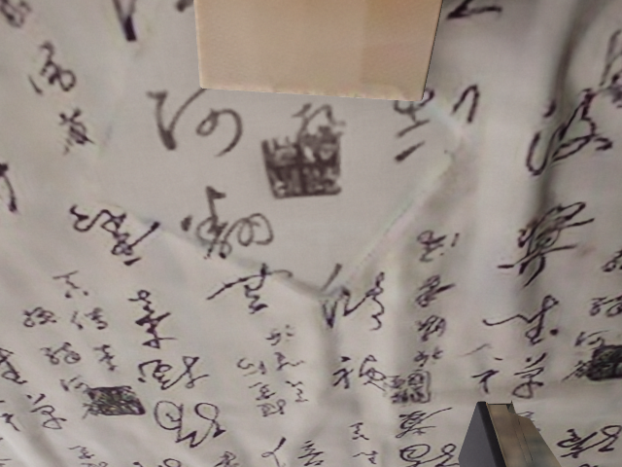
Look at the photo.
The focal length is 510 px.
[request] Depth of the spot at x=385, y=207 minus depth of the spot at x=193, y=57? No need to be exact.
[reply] Roughly 4 centimetres
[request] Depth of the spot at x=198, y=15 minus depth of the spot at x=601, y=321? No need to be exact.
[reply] Roughly -15 centimetres
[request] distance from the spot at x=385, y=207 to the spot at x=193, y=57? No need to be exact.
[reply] Roughly 10 centimetres
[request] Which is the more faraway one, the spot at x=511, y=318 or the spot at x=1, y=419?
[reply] The spot at x=1, y=419
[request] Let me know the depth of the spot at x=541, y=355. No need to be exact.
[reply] Roughly 29 centimetres
